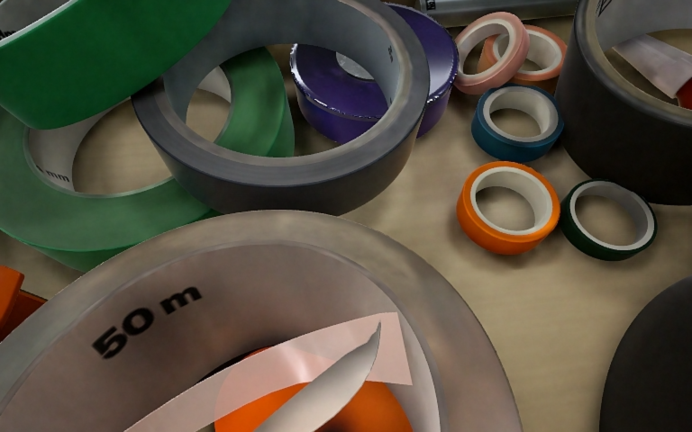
Input: Could you check if the small blue tape roll seen at (544, 112) is closer to the camera than 30 cm? Yes or no?
Output: Yes.
Input: I'd like to know which is nearer the camera: the small pink tape roll seen at (470, 39) or the small orange tape roll seen at (477, 224).
Output: The small orange tape roll.
Input: depth of the small green tape roll seen at (616, 194)
Measure in cm.
Output: 14.7 cm.
Input: Tell me if pixel (592, 286) is farther away than pixel (318, 401). Yes or no?
Output: Yes.
Input: How much distance separates the camera from pixel (358, 129) in cm?
Output: 15.5 cm.
